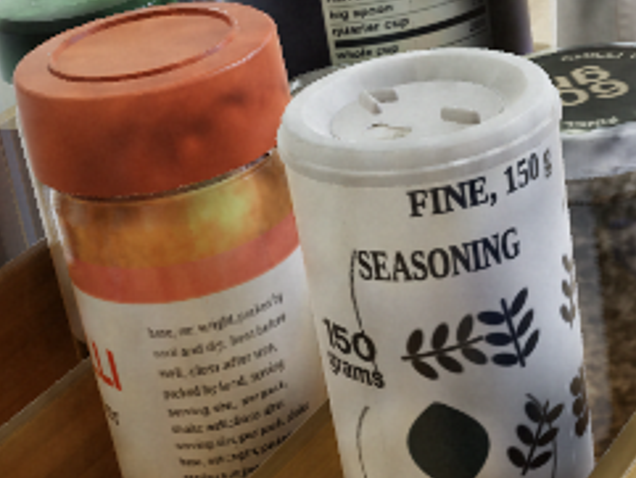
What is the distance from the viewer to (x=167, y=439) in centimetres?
34.3

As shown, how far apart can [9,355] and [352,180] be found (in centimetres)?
18.2

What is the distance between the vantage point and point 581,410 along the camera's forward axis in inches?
11.92

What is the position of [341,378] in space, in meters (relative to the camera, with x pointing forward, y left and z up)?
(0.296, -0.004, -0.026)

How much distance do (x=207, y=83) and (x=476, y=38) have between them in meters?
0.13

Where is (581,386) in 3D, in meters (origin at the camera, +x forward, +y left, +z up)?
(0.302, -0.049, -0.027)

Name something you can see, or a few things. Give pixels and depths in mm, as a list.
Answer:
- white shaker [473,231]: 272 mm

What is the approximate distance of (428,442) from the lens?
11.41 inches

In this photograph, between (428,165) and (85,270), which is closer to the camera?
(428,165)

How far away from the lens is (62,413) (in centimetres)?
35.9

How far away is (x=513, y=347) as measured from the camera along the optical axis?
28.3 cm

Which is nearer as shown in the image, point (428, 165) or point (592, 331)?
point (428, 165)

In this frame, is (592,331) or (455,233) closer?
(455,233)

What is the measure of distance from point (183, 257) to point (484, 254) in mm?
73

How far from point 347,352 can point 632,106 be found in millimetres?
83

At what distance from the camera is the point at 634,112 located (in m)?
0.33

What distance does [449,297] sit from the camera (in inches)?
10.87

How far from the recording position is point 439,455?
29.1 cm
